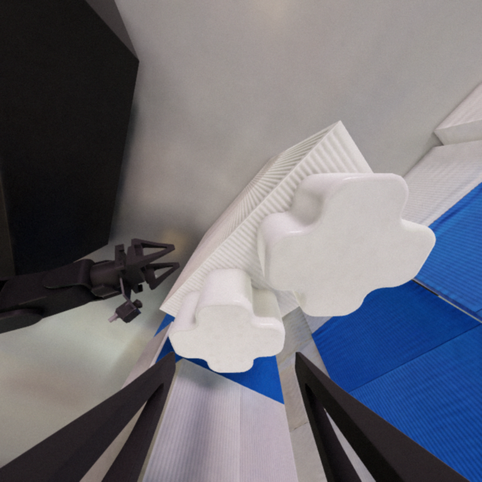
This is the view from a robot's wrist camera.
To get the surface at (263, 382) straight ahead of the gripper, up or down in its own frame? down
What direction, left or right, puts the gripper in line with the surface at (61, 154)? left
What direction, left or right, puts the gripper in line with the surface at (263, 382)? right
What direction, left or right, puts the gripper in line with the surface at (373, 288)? right
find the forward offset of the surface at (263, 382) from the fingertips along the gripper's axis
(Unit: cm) 22.8 centimetres
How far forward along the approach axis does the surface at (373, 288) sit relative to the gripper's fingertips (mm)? 33 millimetres
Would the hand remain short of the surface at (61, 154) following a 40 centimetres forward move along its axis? no
